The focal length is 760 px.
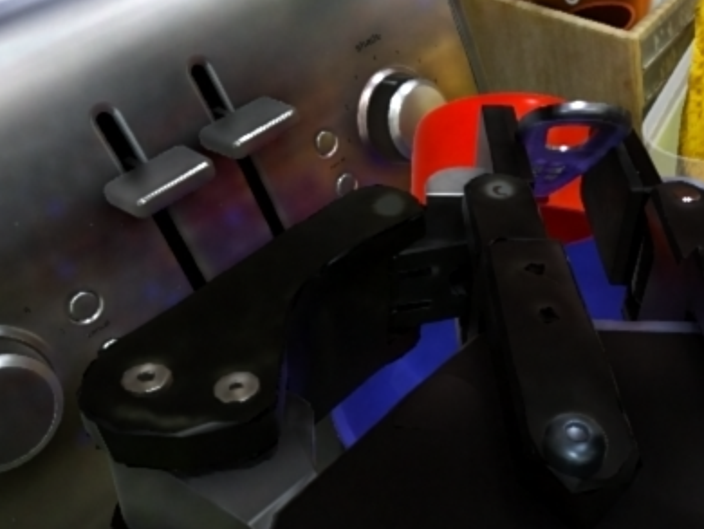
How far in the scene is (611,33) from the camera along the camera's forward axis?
1.144ft

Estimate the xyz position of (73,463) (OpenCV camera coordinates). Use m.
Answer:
(-0.082, 0.059, 0.243)

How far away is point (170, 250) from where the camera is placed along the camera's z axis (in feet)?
0.821

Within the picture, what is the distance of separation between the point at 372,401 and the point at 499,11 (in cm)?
21.5

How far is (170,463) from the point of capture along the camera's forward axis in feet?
0.273

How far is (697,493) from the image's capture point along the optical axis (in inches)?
2.94

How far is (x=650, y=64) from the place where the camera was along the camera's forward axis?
36.0 cm

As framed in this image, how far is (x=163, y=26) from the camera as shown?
0.240 metres

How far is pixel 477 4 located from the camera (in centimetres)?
39.2

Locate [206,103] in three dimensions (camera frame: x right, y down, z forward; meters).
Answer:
(-0.046, -0.052, 0.251)

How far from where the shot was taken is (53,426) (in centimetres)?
22.0

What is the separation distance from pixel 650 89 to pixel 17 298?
297 millimetres

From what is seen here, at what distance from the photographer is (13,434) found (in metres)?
0.213

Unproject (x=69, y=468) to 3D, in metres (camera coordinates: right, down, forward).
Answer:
(-0.083, 0.060, 0.242)
